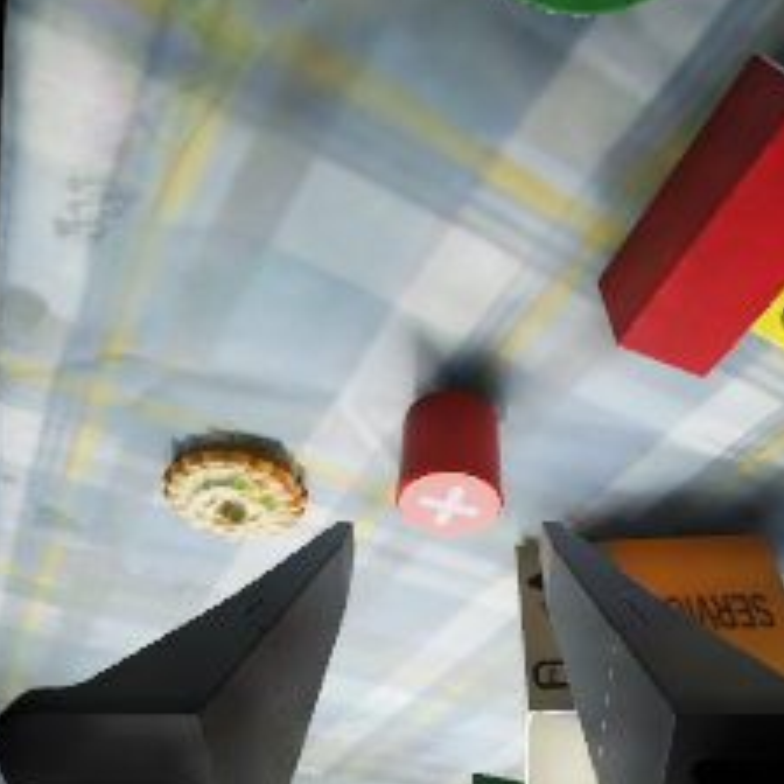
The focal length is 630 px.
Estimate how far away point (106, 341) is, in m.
0.168
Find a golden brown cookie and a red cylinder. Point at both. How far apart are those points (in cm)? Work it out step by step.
Golden brown cookie: pixel (264, 491), depth ≈ 19.4 cm
Red cylinder: pixel (435, 449), depth ≈ 16.0 cm
Difference across the image ≈ 5.7 cm
Depth difference = 19.4 − 16.0 = 3.4 cm
Straight-line distance = √(difference across the image² + depth difference²) = √(5.7² + 3.4²) = 6.6 cm
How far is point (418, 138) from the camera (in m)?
0.134
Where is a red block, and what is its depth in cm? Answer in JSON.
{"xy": [754, 145], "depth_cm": 11.2}
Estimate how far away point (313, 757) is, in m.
0.348
